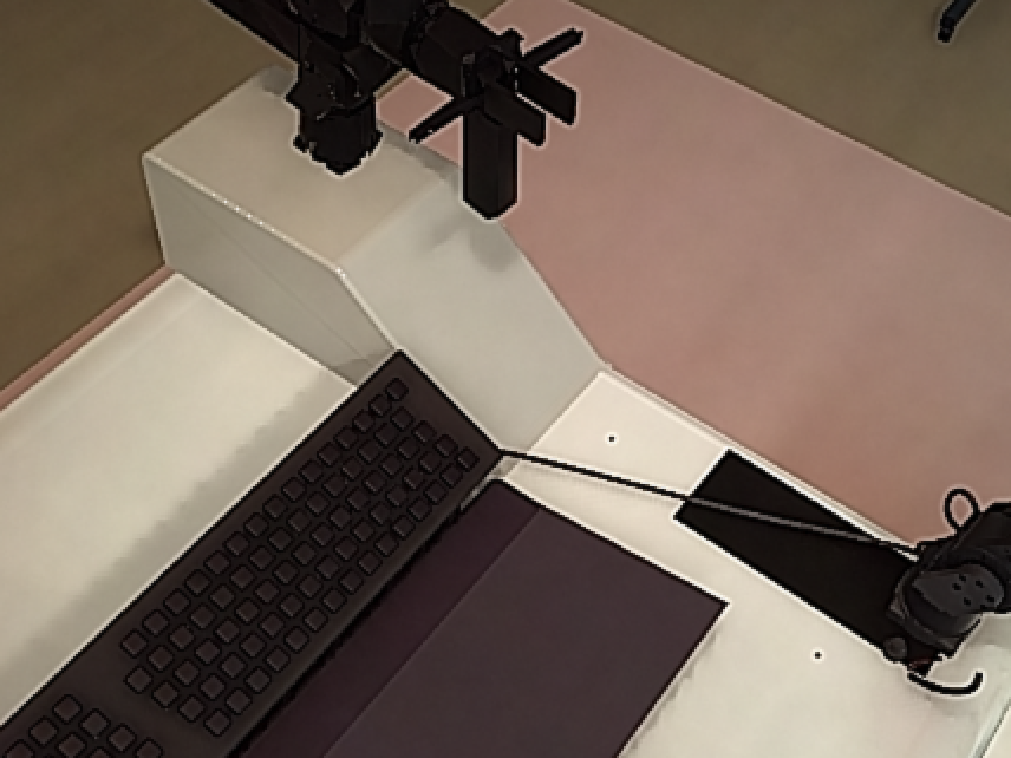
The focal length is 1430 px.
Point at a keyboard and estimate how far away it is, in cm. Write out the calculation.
Pixel: (362, 489)
Opposite edges: (165, 570), (288, 696)
Apparent size = √((288 − 165)² + (696 − 570)²) = 176 px
Real size ≈ 12.1 cm
Distance = focal length × real size / apparent size = 1430 × 12.1 / 176 = 98.3 cm
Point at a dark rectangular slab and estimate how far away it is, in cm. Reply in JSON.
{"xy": [537, 695], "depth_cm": 100.6}
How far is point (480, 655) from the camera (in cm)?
103.2
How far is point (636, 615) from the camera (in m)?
1.049
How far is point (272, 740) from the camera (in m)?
0.986
